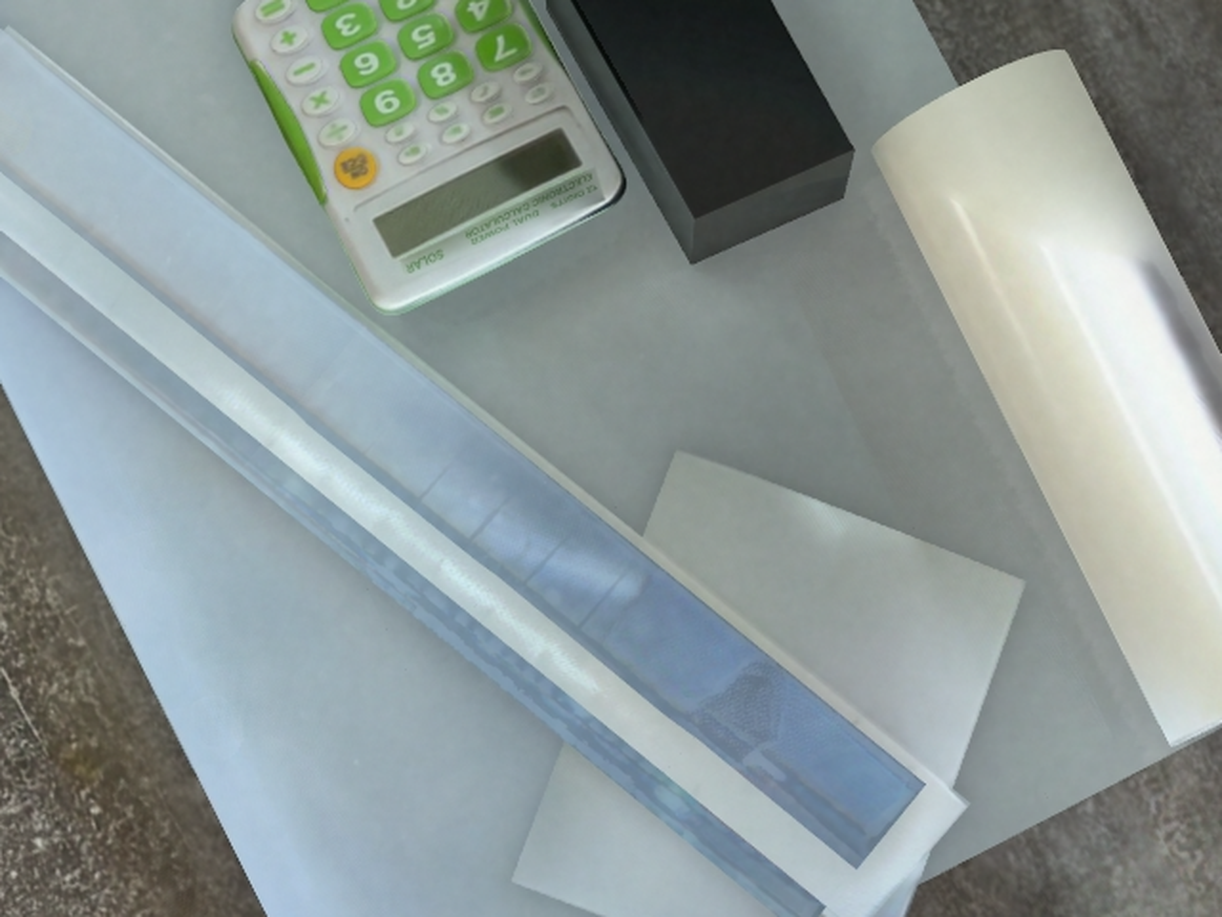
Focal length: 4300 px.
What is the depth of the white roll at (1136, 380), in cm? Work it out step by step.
Real size ≈ 8.3 cm
Endpoints: (1017, 441), (1215, 341)
Apparent size = sqrt((1215 - 1017)^2 + (441 - 341)^2) = 222 px
Depth = focal length * real size / apparent size = 4300 * 8.3 / 222 = 160.8 cm
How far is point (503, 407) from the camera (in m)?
1.68
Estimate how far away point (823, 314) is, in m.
1.69
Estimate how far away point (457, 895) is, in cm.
165.5
